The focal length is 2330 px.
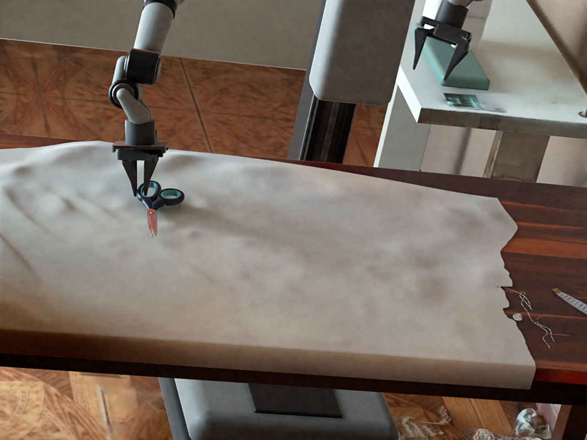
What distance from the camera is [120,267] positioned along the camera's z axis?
4237 millimetres

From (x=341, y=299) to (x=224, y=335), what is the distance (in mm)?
297

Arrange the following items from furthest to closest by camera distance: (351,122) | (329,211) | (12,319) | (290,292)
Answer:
(351,122) → (329,211) → (290,292) → (12,319)

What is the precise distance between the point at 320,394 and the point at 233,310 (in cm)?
103.9

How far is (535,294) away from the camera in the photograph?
14.673ft

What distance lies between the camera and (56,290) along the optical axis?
13.519 feet

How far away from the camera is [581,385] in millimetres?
4351

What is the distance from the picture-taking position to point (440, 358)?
13.715ft

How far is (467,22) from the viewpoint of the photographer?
535.0 centimetres

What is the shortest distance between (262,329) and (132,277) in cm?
26.2

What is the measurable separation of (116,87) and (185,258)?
36.2 centimetres

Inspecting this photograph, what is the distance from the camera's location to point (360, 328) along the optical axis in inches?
165.94

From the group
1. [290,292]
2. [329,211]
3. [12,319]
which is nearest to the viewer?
[12,319]

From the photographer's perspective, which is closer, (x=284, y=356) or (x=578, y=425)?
(x=284, y=356)

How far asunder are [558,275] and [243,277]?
66.5cm

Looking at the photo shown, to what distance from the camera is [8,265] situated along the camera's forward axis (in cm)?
414.9

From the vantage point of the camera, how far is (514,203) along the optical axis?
4810 mm

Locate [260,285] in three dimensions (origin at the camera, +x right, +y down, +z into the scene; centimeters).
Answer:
(-6.1, 12.0, 428.2)

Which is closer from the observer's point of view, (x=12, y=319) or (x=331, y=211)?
(x=12, y=319)

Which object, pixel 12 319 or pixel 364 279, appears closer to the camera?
pixel 12 319

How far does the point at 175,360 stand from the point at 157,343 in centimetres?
4.9

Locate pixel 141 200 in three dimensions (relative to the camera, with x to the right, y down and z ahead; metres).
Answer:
(-0.288, -0.036, 4.440)

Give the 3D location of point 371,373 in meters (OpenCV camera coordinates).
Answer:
(0.138, 0.273, 4.159)
